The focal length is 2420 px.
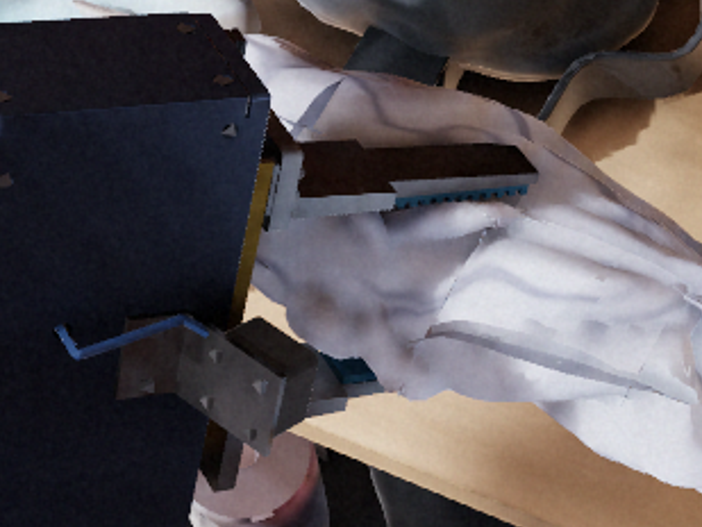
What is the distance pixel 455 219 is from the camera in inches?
26.83

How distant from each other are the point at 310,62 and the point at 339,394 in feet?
0.327

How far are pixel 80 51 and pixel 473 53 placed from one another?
0.933 feet

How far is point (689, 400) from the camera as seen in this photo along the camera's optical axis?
69.9 centimetres

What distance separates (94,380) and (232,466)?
0.064 meters

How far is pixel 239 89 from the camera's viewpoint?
0.618 m

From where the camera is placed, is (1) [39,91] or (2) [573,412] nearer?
(1) [39,91]

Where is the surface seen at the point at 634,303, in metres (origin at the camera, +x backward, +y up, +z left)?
(-0.683, -0.011, -0.081)

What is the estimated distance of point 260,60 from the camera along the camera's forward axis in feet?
2.364

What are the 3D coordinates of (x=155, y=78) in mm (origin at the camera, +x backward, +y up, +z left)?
(-615, 47, 49)

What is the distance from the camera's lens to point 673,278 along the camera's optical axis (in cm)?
69.0

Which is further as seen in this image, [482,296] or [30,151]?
[482,296]

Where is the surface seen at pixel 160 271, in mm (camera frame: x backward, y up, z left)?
(-638, -2, 50)

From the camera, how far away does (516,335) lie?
2.277 feet

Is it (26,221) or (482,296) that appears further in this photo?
(482,296)

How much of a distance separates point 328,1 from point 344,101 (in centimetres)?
18.4

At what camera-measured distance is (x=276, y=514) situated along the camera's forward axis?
1.354m

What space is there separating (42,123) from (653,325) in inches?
7.72

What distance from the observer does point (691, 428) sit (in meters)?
0.688

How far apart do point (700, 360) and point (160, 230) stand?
172 millimetres

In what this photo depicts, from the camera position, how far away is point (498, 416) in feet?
2.871
